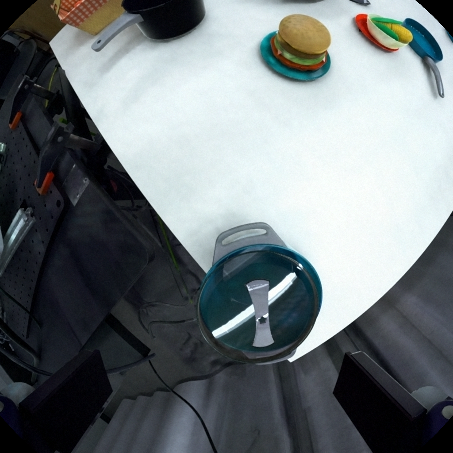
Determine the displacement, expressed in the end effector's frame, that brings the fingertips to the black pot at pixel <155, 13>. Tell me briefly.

Shift 9.0 centimetres left, 33.0 centimetres up and 7.4 centimetres forward.

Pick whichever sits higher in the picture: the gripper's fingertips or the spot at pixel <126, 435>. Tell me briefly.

The gripper's fingertips are higher in the picture.

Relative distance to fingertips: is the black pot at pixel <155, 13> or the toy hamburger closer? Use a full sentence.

The jaws are nearer to one of the black pot at pixel <155, 13> and the toy hamburger, namely the toy hamburger.

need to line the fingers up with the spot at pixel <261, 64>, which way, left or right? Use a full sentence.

Relative to my fingers, the spot at pixel <261, 64> is on my right.

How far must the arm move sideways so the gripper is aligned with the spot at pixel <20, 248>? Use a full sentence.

The arm's lateral step to align the jaws with the spot at pixel <20, 248> is 37.2 centimetres left.

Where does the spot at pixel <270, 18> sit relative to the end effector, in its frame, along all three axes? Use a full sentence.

The TCP reaches the spot at pixel <270, 18> after a tool-frame translation of 7.1 centimetres right, 38.4 centimetres up and 12.1 centimetres forward.

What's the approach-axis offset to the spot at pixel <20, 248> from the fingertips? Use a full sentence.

Looking down the gripper's axis, the fingertips are behind the spot at pixel <20, 248> by 16.4 centimetres.

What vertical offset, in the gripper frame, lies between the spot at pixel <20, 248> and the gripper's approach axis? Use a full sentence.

For the arm to point straight at the spot at pixel <20, 248>, its up/down shift in the gripper's own frame is 1.7 centimetres up.

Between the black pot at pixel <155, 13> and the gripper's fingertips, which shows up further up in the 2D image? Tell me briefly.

In the 2D image, the black pot at pixel <155, 13> appears further up.

